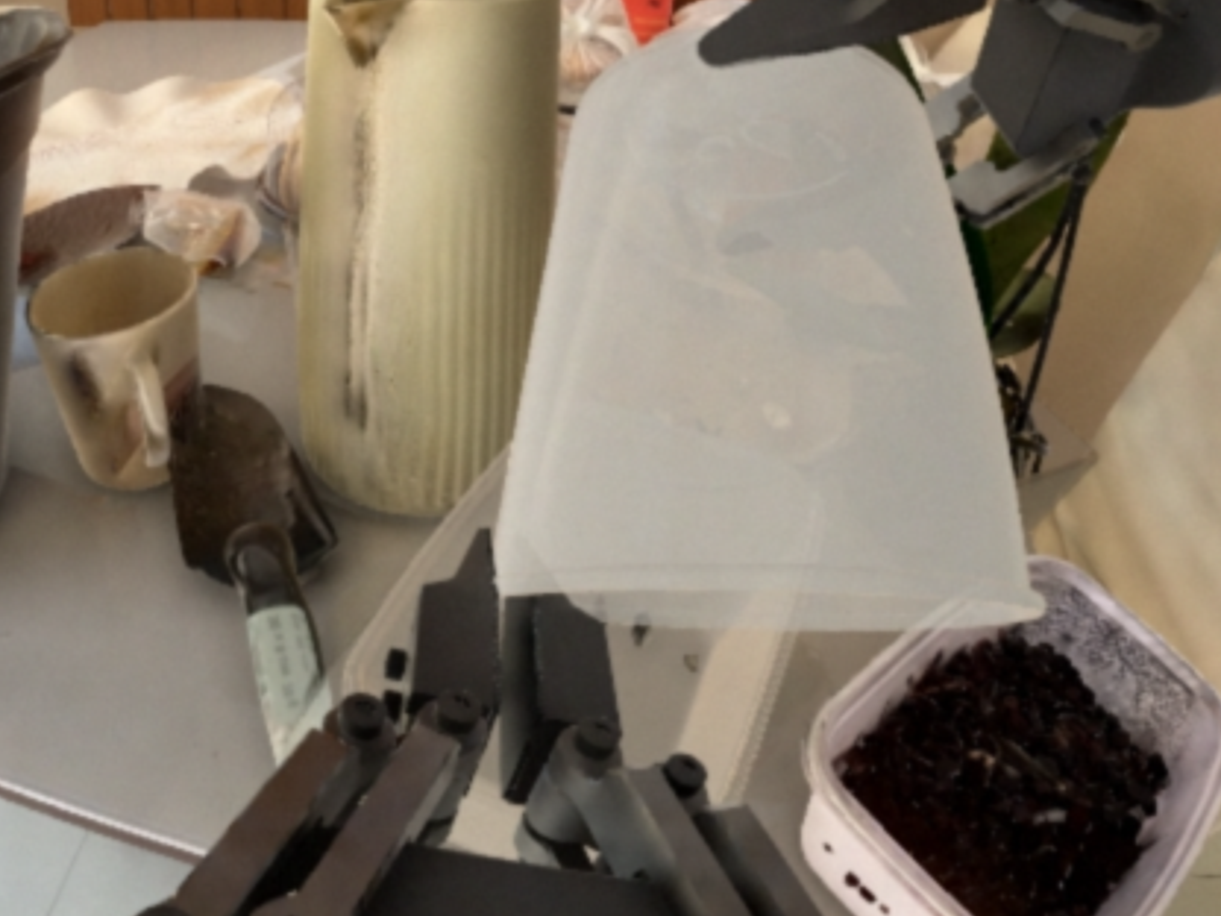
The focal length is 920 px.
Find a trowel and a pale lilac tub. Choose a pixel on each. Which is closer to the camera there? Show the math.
Trowel: at (253, 480), depth ≈ 46.3 cm
Pale lilac tub: at (1187, 706), depth ≈ 34.0 cm
Depths: 34.0 < 46.3
Answer: pale lilac tub
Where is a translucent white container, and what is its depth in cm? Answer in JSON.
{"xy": [700, 430], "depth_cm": 13.8}
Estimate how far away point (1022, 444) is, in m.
0.40
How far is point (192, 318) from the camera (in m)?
0.43
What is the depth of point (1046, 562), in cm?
37.9
